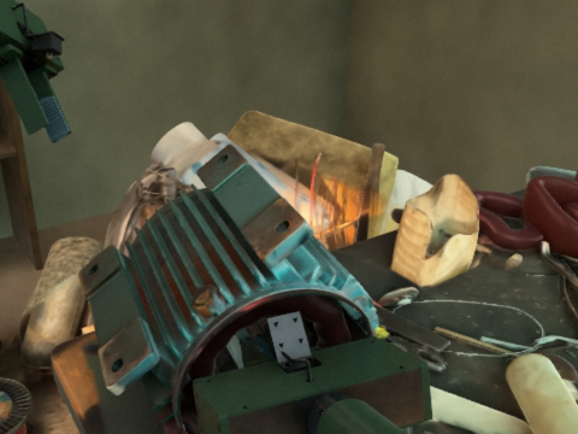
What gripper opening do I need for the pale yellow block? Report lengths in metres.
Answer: Around 0.103 metres across.
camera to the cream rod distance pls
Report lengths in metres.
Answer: Estimated at 0.553 metres.
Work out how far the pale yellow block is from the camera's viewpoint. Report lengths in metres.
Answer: It's roughly 0.798 metres from the lens.
